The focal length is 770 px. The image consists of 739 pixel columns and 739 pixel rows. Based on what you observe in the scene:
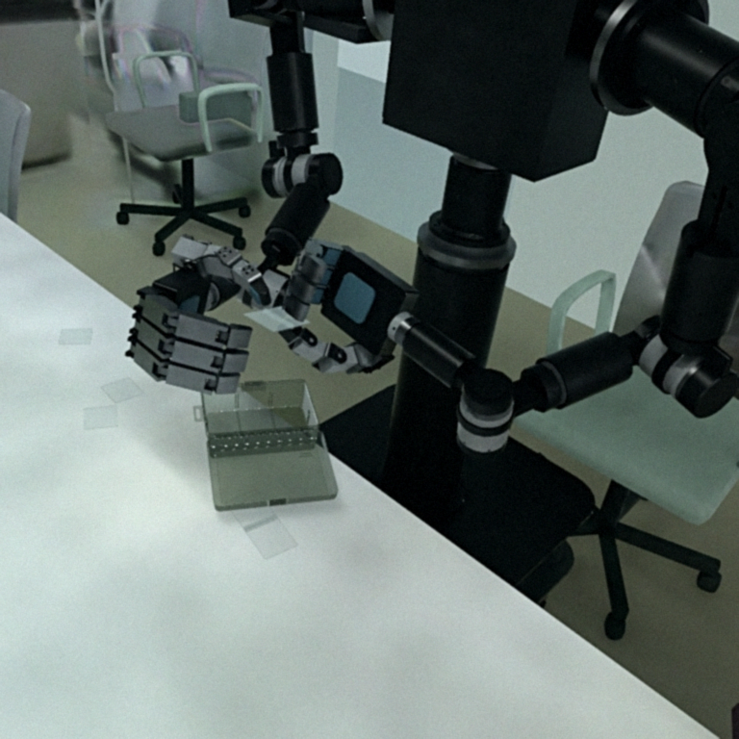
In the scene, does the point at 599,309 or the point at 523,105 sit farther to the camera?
the point at 599,309

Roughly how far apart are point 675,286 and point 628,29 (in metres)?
0.305

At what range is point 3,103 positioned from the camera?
1853 mm

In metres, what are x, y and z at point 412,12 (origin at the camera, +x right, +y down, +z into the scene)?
(0.061, -0.505, 1.092)

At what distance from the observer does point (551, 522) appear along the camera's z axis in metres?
1.548

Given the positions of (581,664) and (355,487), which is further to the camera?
(355,487)

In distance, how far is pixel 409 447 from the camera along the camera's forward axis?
4.736 ft

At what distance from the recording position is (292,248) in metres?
1.255

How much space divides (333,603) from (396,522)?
0.527 feet

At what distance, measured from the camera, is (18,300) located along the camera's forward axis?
4.548ft

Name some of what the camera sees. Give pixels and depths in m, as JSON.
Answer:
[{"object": "clear divider", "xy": [281, 321], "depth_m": 0.984}, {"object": "clear grey plastic box", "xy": [269, 442], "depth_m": 1.094}]

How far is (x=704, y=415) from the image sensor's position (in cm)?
99.1

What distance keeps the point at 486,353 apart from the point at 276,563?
22.59 inches

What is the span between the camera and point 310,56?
4.357 feet

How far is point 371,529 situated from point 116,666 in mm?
353

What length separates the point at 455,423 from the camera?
1.402m

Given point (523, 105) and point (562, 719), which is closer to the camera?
point (562, 719)

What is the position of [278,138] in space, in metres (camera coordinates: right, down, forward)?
(-0.160, -0.408, 1.360)
